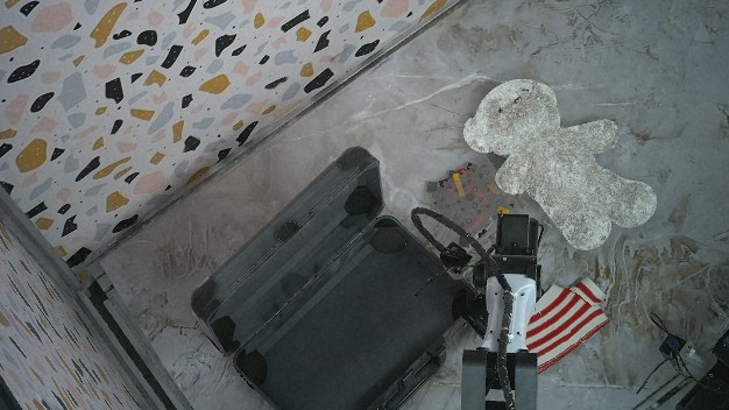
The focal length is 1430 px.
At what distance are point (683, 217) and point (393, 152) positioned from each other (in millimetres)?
475

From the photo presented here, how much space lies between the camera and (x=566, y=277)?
2.222 metres

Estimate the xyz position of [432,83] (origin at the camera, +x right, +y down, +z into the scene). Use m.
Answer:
(0.114, -0.203, 2.391)

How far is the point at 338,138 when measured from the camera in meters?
2.369

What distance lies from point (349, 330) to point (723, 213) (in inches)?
24.02

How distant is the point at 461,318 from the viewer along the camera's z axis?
2090 mm

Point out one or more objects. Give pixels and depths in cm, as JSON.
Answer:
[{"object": "light grey teddy bear", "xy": [536, 146], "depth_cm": 223.9}]

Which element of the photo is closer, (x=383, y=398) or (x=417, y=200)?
(x=383, y=398)

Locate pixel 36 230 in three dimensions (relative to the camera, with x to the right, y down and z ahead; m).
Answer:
(-0.488, 0.037, 2.135)

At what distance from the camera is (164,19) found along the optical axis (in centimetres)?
201.3

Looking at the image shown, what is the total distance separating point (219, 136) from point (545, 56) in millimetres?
557

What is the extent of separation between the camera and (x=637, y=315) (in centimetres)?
218.5

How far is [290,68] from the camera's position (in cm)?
233.1

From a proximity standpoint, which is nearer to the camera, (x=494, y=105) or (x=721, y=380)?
(x=721, y=380)

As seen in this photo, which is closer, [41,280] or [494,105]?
[41,280]

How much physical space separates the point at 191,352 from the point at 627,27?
0.895 meters

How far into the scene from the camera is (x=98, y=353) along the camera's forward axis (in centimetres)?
222.5

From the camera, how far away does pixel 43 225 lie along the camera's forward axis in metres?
2.198
